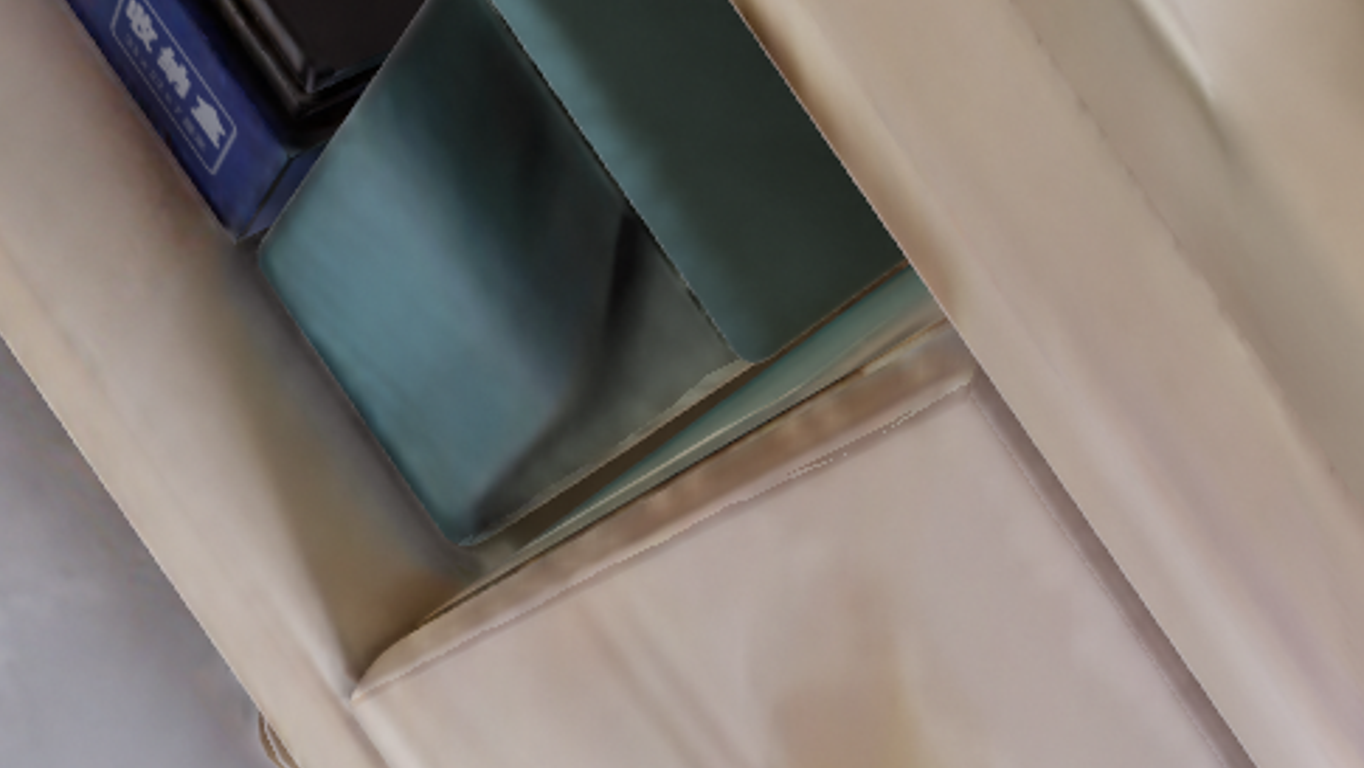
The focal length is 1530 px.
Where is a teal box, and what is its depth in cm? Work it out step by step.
Position in the image: (482, 406)
Endpoints: (354, 107), (607, 462)
Span in pixels = sqrt((607 - 354)^2 + (462 - 107)^2) = 436 px
Physical span: about 11.3 cm
Distance from the camera = focal length * physical span / span in pixels = 1530 * 11.3 / 436 = 39.7 cm
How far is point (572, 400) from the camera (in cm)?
39.1
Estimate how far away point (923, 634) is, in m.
0.255
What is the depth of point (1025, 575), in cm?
23.2
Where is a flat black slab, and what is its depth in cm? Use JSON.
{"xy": [232, 9], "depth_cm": 42.6}
